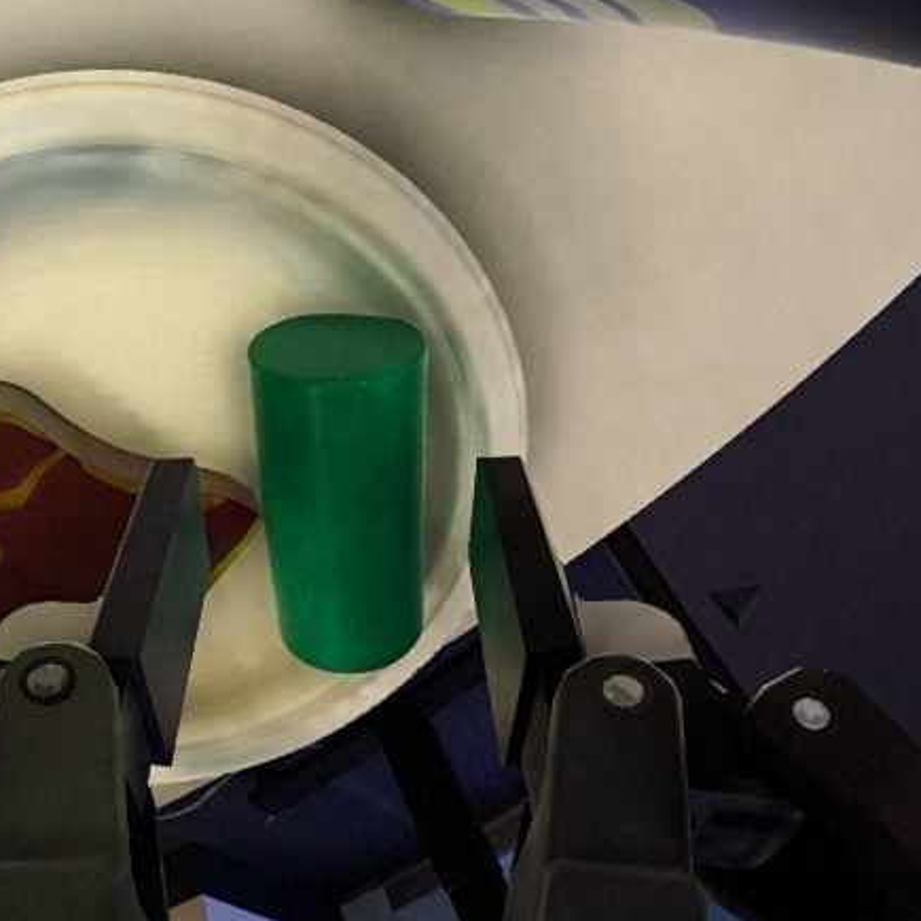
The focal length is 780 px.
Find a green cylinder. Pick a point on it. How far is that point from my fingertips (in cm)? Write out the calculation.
Where the fingertips would meet: pixel (340, 512), depth ≈ 11.1 cm
Green cylinder: pixel (369, 411), depth ≈ 11.4 cm
Ahead = object depth - fingertip depth = 11.4 - 11.1 = 0.3 cm
Right of the fingertips ≈ 0.4 cm
Down from the fingertips ≈ -1.4 cm
Straight-line distance = √(ahead² + right² + down²) = √(0.3² + 0.4² + (-1.4)²) = 1.5 cm
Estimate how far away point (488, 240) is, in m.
0.143
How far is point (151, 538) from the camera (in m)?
0.088
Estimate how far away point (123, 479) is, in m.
0.131
